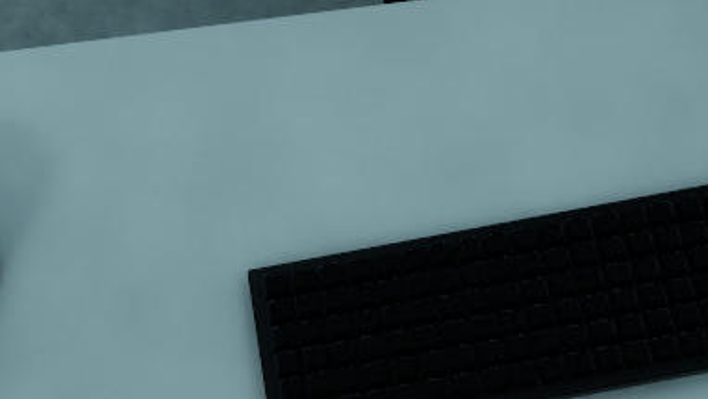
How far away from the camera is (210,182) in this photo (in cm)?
145.8

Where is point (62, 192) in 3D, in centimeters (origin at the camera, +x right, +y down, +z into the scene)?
(-20.6, -0.5, 146.6)

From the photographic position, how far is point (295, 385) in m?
1.367

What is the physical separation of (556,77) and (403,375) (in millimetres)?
254

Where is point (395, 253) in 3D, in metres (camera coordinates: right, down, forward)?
(0.028, 0.037, 1.408)

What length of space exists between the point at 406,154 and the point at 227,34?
0.546ft

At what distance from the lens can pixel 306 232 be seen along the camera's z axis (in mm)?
1435

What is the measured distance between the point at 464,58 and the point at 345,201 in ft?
0.454

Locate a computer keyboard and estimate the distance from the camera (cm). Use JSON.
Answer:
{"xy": [336, 331], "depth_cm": 138.0}

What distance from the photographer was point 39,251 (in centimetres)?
144.9

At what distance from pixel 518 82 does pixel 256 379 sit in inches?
11.16

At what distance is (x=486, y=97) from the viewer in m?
1.466

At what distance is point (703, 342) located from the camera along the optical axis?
4.435 feet

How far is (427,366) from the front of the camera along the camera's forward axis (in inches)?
53.68

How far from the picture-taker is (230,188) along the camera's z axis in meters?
1.455
